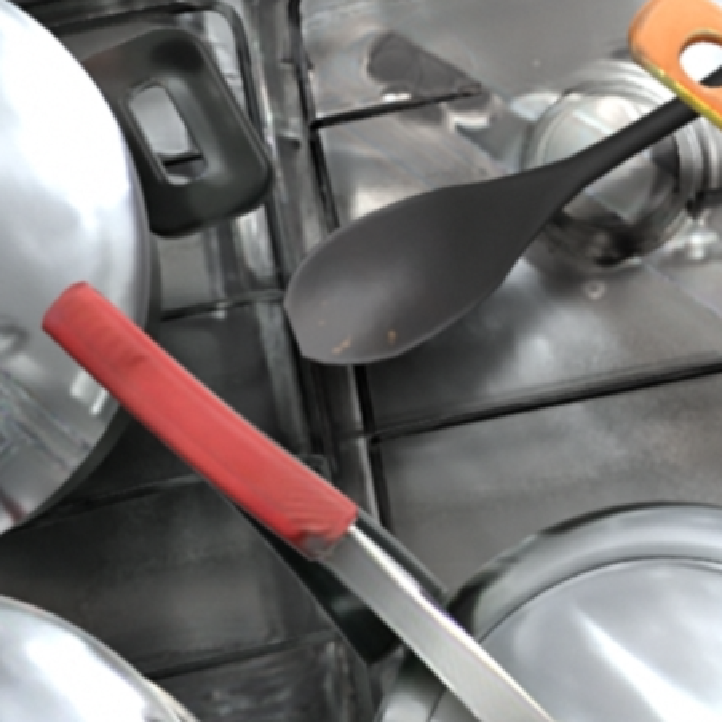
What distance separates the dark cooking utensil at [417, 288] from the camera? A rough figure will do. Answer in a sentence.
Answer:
The dark cooking utensil at [417, 288] appears at a camera distance of 98 cm.
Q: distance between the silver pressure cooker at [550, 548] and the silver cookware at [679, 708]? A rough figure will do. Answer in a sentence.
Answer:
The silver pressure cooker at [550, 548] and the silver cookware at [679, 708] are 6 cm apart.
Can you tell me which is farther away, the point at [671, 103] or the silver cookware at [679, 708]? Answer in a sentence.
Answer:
Between the point at [671, 103] and the silver cookware at [679, 708], the object deeper in the scene is the point at [671, 103].
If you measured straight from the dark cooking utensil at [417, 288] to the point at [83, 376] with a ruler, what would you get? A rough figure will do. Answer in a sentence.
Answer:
Measured point to point, the dark cooking utensil at [417, 288] and the point at [83, 376] are 15 cm apart.
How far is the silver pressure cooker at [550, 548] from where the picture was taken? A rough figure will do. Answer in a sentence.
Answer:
The camera is separated from the silver pressure cooker at [550, 548] by 80 cm.
